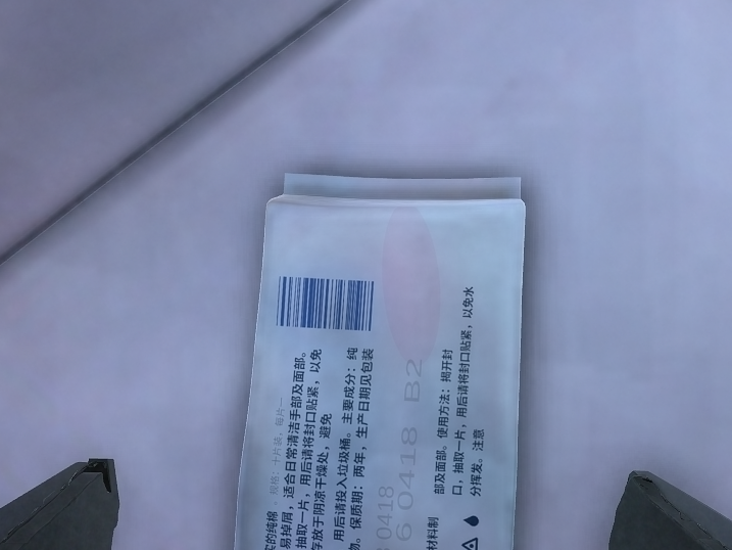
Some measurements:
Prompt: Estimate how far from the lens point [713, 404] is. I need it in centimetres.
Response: 11.8 cm.

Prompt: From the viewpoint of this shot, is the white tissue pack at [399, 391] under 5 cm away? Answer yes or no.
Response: No.

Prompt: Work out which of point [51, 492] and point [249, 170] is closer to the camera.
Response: Point [51, 492].

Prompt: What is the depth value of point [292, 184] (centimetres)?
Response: 11.8 cm.

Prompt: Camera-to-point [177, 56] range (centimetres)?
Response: 11.3 cm.

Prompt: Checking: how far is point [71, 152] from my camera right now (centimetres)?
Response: 11.8 cm.

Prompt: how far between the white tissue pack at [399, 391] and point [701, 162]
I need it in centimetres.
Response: 6.9 cm.

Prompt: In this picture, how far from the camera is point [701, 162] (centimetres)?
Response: 12.1 cm.

